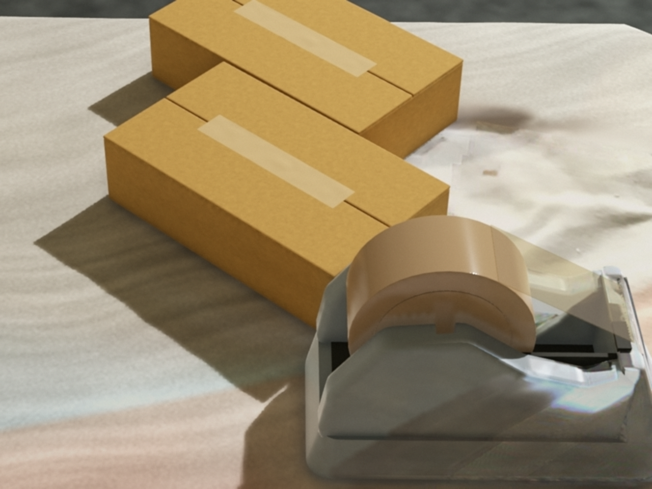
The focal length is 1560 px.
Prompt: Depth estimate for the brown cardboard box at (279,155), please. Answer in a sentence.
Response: From the viewpoint of this photo, the brown cardboard box at (279,155) is 102.6 centimeters away.

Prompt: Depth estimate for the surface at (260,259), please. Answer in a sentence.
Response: From the viewpoint of this photo, the surface at (260,259) is 98.5 centimeters away.

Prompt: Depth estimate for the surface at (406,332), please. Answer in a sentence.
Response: From the viewpoint of this photo, the surface at (406,332) is 84.2 centimeters away.

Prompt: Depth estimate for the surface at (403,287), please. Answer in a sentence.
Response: From the viewpoint of this photo, the surface at (403,287) is 83.5 centimeters away.

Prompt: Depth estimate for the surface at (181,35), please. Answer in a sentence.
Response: From the viewpoint of this photo, the surface at (181,35) is 112.7 centimeters away.

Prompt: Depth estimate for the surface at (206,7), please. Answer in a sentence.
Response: From the viewpoint of this photo, the surface at (206,7) is 115.2 centimeters away.

